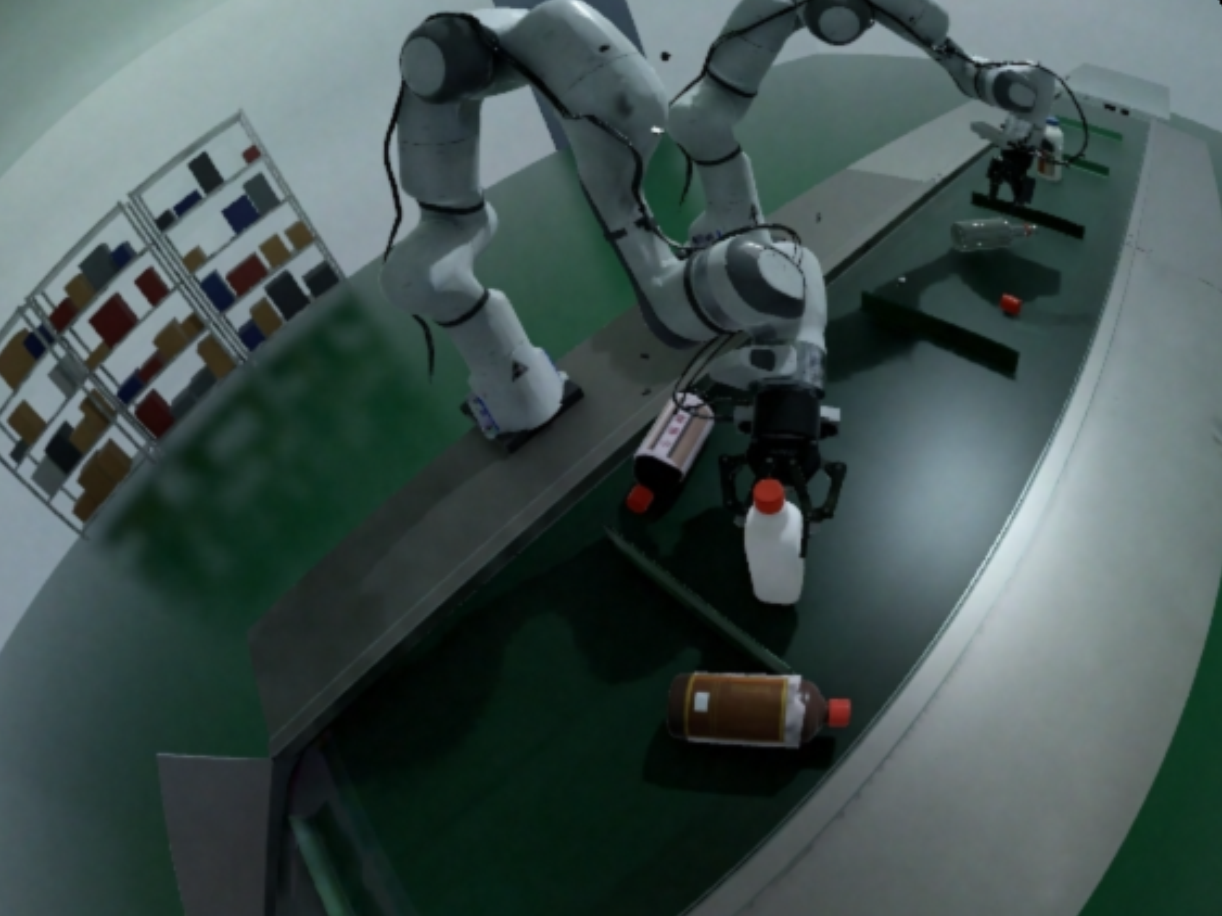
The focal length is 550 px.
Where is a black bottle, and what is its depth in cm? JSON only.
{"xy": [669, 433], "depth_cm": 74.6}
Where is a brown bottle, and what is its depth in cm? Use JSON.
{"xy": [749, 704], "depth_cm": 48.7}
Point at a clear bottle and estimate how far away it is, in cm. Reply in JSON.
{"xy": [960, 235], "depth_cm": 90.3}
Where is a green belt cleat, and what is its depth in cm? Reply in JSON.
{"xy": [626, 548], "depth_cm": 71.9}
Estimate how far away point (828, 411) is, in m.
0.607
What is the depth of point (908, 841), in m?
0.397
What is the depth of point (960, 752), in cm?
42.9
